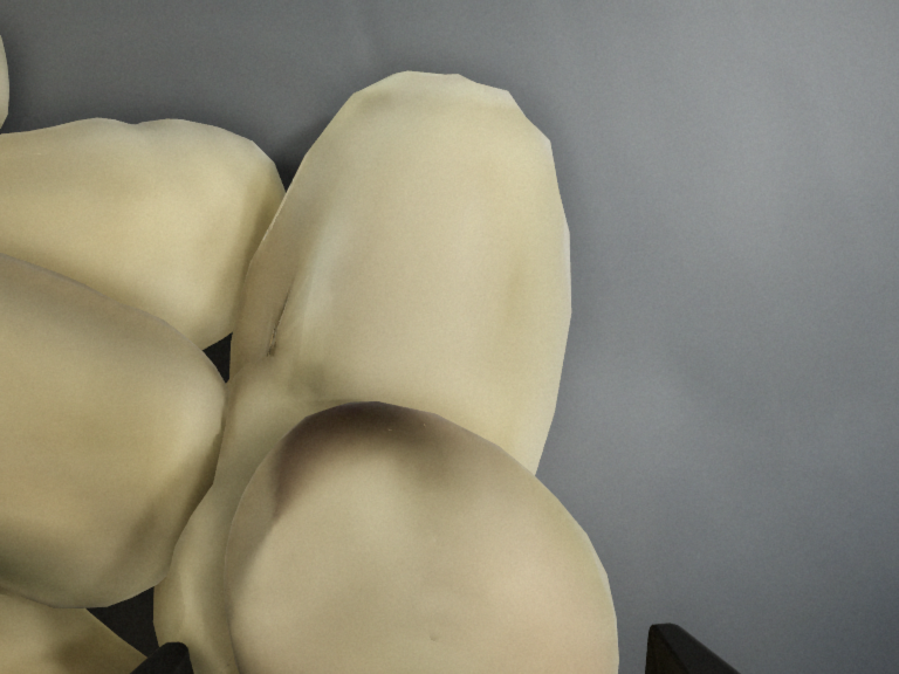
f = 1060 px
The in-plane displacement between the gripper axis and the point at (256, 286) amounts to 1.8 cm to the left and 3.7 cm up.
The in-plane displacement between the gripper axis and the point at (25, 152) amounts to 4.5 cm to the left and 5.0 cm up.
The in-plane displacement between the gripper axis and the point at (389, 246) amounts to 0.3 cm to the left and 4.8 cm up.
